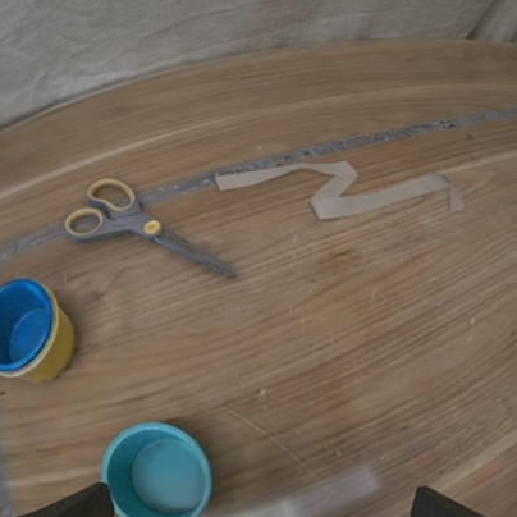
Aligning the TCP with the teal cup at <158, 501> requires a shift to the left.
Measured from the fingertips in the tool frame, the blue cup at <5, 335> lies 23.5 cm left, 1.3 cm down and 17.1 cm forward.
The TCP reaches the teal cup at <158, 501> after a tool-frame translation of 7.8 cm left, 11.0 cm down and 10.7 cm forward.
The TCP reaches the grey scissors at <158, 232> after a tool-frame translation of 10.2 cm left, 7.1 cm up and 24.8 cm forward.
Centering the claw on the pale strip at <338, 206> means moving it 6.8 cm right and 9.4 cm up.
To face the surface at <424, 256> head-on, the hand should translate 15.0 cm right and 4.8 cm up.
